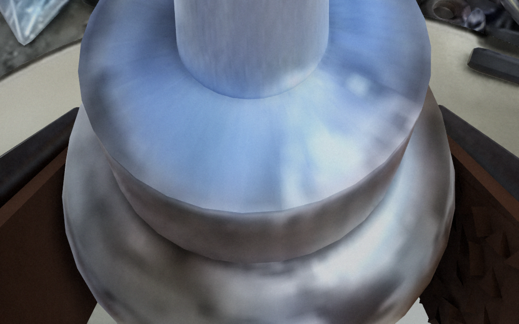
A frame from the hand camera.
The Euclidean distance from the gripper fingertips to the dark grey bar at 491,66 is 13.2 cm.
